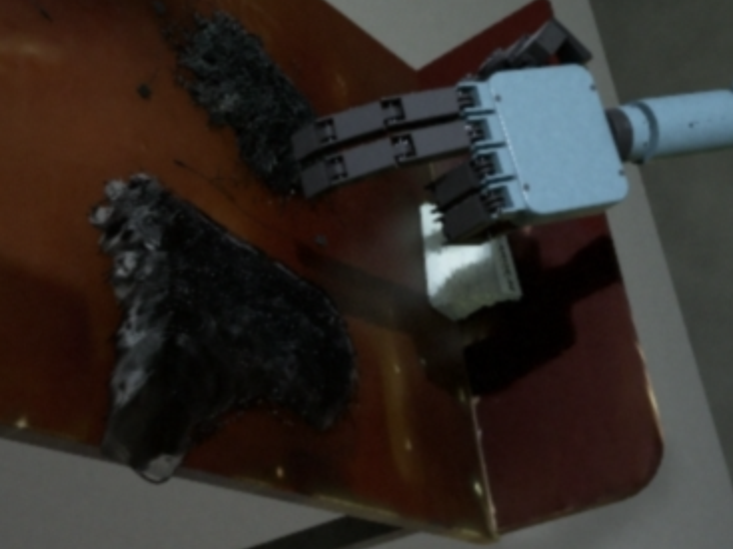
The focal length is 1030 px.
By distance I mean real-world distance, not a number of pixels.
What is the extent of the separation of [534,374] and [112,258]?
1.497ft

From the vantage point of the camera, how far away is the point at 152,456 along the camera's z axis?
0.651 meters

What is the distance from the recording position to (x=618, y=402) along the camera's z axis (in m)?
0.923

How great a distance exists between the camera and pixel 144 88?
79.1 centimetres

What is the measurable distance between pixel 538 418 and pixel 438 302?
152mm

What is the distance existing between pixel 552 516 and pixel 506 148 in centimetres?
38.2

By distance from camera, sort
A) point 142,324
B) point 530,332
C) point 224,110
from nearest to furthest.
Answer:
1. point 142,324
2. point 224,110
3. point 530,332

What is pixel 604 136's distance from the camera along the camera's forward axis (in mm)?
742

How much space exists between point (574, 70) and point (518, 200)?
11.9 cm

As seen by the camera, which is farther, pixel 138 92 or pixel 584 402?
pixel 584 402

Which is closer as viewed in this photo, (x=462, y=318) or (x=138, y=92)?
(x=138, y=92)

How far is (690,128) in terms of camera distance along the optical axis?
30.14 inches

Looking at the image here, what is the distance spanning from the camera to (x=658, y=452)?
2.921ft

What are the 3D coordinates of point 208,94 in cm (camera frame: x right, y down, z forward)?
(-13.1, -14.9, 84.9)

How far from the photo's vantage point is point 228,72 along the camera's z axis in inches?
34.39

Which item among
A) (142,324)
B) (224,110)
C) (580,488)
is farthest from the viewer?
(580,488)

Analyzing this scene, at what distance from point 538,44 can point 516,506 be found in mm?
435

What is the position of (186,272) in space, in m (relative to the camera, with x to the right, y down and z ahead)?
(-0.128, -0.001, 0.731)

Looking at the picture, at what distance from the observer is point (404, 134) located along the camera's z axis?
701 mm

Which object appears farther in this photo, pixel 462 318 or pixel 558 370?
pixel 462 318

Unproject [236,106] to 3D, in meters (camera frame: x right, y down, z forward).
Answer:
(-0.109, -0.141, 0.859)

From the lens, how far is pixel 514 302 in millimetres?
1030

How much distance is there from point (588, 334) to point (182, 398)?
43.6 centimetres
